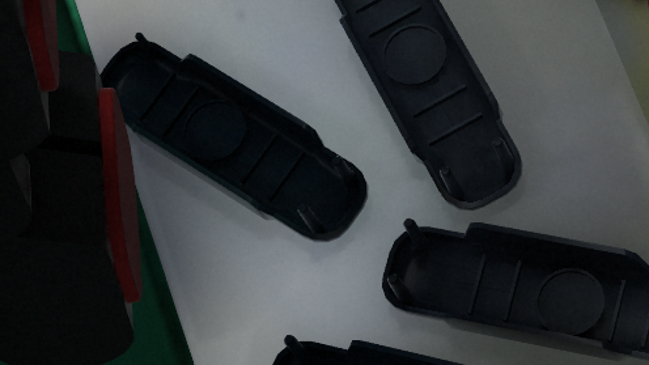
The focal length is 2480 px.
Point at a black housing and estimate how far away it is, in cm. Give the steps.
Pixel: (194, 122)
Opposite edges: (206, 181), (260, 95)
Size in the image = √((260 - 206)² + (181 - 95)²) = 102 px
Real size ≈ 2.8 cm
Distance from the camera = focal length × real size / size in the image = 2480 × 2.8 / 102 = 68.1 cm
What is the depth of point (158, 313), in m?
0.69
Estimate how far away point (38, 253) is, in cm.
40.9
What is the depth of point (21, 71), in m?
0.36
